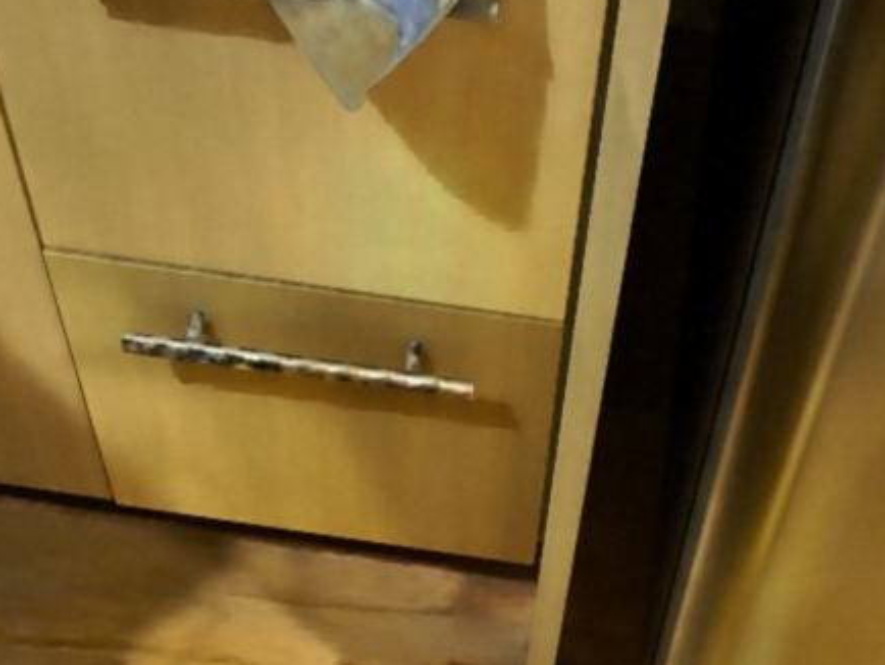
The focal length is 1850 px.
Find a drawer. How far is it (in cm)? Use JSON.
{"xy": [196, 388], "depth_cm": 114.4}
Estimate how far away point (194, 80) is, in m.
0.90
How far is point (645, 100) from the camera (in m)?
0.73
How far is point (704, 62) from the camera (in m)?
1.64
